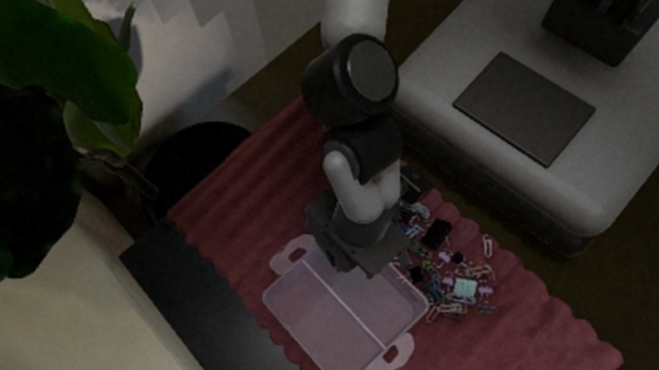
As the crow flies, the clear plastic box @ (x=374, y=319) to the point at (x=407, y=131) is 50.3 cm.
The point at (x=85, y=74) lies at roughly 27.4 cm from the camera.
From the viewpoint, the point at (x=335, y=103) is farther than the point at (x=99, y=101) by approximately 9.7 cm.
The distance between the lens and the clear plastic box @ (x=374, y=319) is 57.7 cm.
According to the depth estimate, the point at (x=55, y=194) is 38.4 cm from the camera.
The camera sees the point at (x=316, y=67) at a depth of 38.8 cm.
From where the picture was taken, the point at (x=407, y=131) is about 98.6 cm away.
